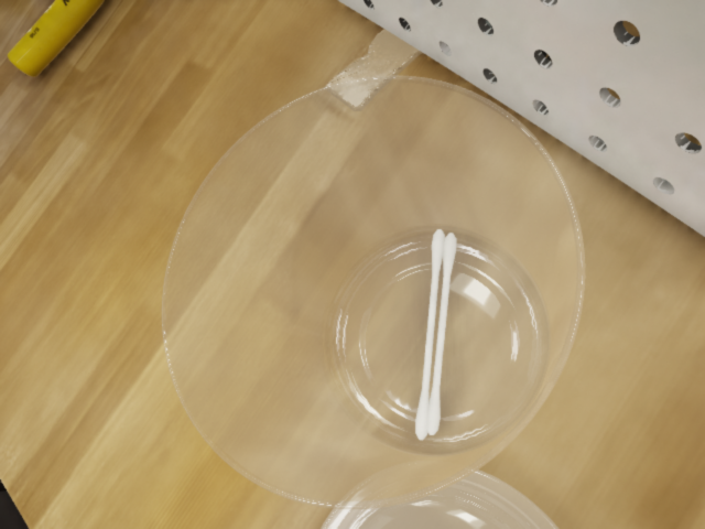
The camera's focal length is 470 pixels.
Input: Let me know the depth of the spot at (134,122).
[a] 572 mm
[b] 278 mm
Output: b
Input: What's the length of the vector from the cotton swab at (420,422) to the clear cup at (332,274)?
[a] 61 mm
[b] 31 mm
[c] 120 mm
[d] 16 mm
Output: a
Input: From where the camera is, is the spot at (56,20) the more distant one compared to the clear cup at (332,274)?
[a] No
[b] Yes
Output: b
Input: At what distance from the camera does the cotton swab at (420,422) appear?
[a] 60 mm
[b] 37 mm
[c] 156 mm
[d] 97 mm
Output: c
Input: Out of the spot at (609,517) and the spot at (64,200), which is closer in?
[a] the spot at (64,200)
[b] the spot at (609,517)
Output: b
